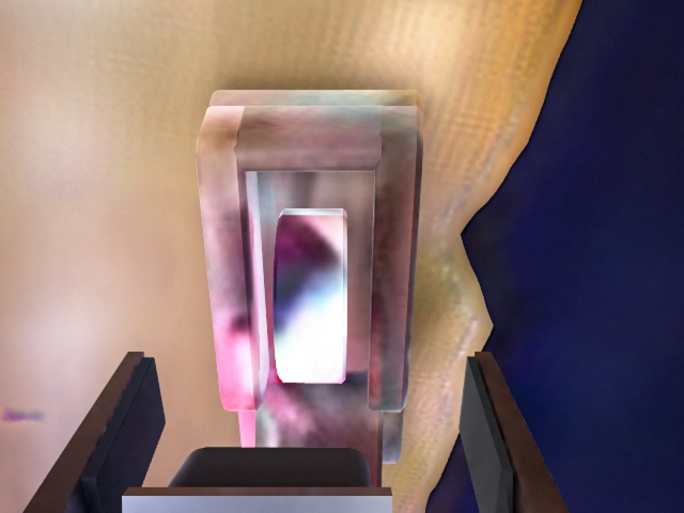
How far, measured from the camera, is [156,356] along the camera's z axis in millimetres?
235

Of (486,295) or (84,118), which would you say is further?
(486,295)

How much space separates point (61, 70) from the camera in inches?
7.32

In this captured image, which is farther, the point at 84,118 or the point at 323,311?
the point at 84,118

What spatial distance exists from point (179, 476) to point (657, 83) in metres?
0.181

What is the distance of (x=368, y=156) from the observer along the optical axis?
5.47 inches

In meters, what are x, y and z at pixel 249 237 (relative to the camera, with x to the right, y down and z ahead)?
(-0.023, -0.005, 0.149)

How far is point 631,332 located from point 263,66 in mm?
164

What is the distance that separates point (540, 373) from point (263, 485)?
189 mm

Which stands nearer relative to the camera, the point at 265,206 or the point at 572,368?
the point at 265,206

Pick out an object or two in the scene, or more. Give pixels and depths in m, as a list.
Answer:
- tape dispenser (317,357): 0.147 m

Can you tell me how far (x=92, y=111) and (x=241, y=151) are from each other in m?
0.081

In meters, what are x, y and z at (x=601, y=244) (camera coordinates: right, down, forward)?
(0.090, -0.004, 0.207)

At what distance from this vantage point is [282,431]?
200 millimetres

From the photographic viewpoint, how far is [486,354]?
152mm

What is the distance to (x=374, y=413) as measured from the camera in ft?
0.668

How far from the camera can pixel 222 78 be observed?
0.187 metres

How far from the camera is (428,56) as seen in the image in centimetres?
18.4
